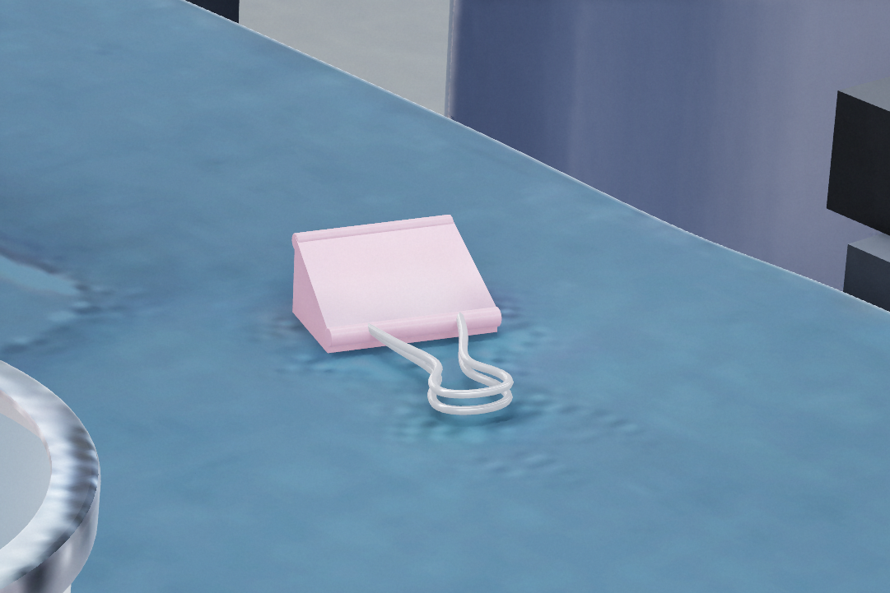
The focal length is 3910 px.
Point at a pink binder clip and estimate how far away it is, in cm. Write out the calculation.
Location: (421, 259)
Opposite edges: (310, 332), (499, 309)
Size in the image = sqrt((499 - 310)^2 + (332 - 309)^2) = 190 px
Actual size ≈ 3.3 cm
Distance = focal length * actual size / size in the image = 3910 * 3.3 / 190 = 67.9 cm
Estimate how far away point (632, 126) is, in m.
0.970
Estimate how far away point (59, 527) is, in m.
0.474
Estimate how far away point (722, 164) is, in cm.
94.9
